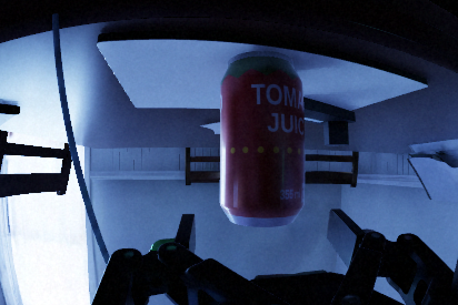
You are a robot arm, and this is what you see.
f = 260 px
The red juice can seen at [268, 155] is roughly 6.1 cm across.
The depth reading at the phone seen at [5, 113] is 27.8 cm.
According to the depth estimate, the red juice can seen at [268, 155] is 16.7 cm from the camera.
